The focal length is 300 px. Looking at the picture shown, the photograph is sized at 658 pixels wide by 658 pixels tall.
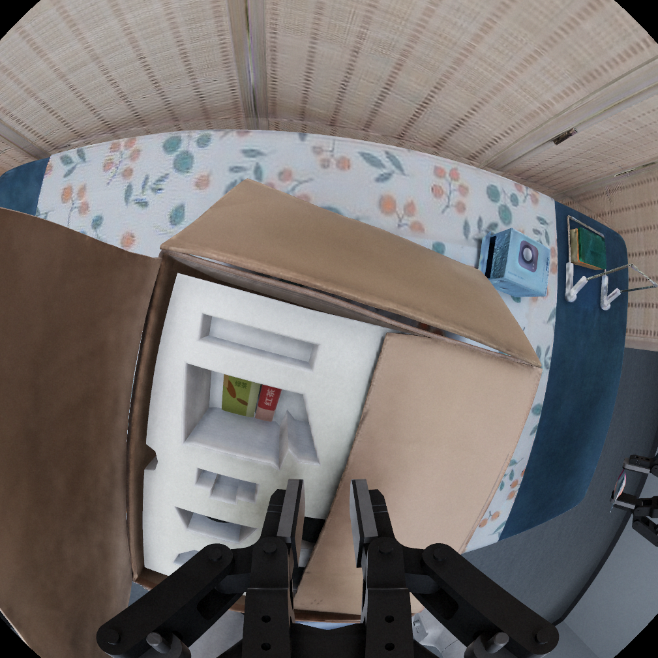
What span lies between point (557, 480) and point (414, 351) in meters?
0.62

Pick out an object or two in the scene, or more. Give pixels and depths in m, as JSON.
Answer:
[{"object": "metal wire stand", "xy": [568, 292], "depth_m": 0.420}, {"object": "small blue box", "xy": [509, 248], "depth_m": 0.329}, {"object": "red tea sachet", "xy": [263, 409], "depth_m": 0.276}]

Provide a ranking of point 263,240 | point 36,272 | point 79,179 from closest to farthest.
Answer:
point 36,272
point 263,240
point 79,179

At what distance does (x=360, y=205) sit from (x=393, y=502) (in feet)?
1.11

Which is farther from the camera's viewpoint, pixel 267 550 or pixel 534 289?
pixel 534 289

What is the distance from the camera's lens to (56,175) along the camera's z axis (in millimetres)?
291

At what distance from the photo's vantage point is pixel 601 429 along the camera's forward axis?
49.1 centimetres

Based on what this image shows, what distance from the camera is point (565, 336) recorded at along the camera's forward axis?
44.0 cm

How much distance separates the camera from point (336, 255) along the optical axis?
231mm

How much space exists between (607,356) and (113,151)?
3.324 ft

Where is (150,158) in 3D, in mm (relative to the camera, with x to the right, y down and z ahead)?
(-247, -237, 318)

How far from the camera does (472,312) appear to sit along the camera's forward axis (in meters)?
0.24

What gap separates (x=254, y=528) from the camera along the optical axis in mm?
214

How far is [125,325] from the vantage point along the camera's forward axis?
0.14 meters

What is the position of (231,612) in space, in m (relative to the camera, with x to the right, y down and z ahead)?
(-0.185, 0.543, 0.372)

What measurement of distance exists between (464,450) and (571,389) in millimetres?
435

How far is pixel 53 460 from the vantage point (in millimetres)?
78

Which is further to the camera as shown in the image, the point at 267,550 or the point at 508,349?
the point at 508,349
